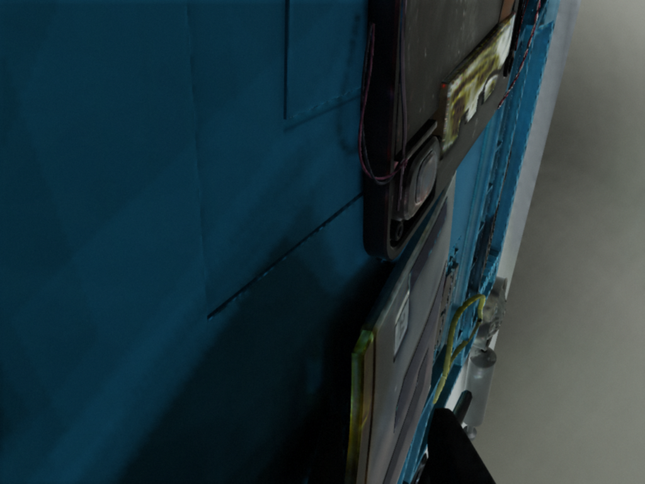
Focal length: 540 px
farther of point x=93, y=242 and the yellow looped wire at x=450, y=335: the yellow looped wire at x=450, y=335
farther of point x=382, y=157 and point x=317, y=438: point x=317, y=438
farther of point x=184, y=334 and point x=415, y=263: point x=415, y=263
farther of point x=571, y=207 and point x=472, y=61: point x=571, y=207
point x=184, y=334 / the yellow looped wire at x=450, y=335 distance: 19.7 centimeters
